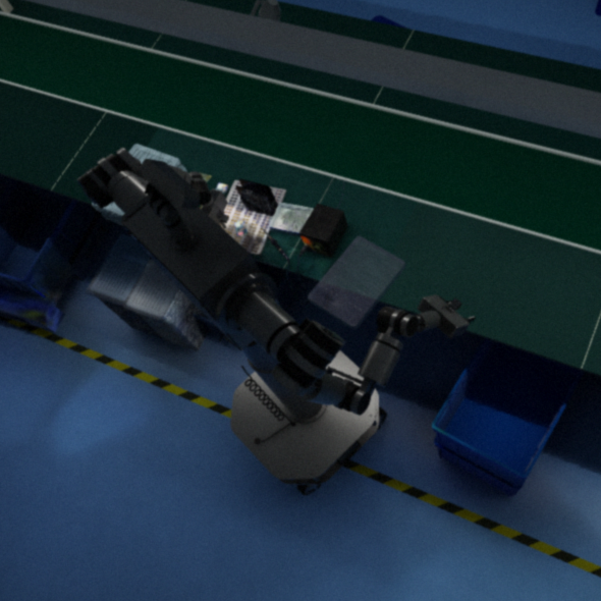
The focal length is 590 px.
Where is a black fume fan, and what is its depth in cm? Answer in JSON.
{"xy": [260, 200], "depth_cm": 234.1}
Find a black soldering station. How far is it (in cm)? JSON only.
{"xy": [323, 229], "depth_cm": 226.8}
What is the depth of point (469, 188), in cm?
238.2
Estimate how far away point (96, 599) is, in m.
2.761
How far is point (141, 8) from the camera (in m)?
1.503
